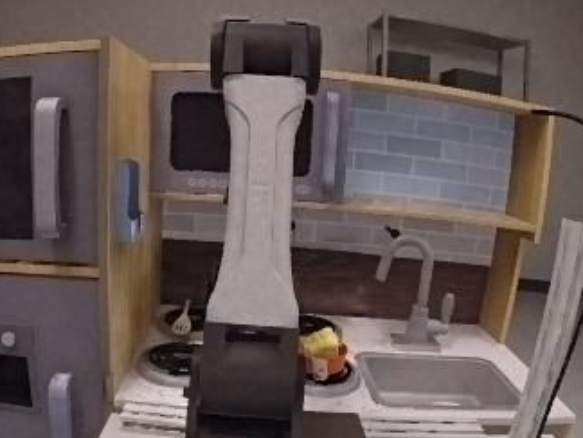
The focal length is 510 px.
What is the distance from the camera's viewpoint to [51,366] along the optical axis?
0.60 metres

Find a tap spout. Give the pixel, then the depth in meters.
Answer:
(380, 271), 0.856 meters

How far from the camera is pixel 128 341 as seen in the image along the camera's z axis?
68.3 centimetres

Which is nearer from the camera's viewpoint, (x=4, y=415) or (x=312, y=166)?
(x=4, y=415)

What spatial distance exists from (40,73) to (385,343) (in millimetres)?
706

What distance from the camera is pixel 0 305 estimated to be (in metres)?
0.58

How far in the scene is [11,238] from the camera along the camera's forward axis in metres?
0.57

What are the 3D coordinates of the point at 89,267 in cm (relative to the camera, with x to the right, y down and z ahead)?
(-24.6, 5.6, 58.3)

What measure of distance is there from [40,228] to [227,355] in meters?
0.33

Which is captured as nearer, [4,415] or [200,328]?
[4,415]

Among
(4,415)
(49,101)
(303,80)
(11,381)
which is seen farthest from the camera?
(11,381)

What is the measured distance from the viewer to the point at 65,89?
0.55 metres

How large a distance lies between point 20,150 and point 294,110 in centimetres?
36.3

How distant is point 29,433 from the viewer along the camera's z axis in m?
0.61

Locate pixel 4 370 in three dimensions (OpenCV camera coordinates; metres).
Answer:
(-0.424, 0.219, 0.643)

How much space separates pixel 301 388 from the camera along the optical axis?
34.3 centimetres

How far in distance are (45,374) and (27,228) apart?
0.20 meters

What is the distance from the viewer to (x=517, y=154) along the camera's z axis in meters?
0.93
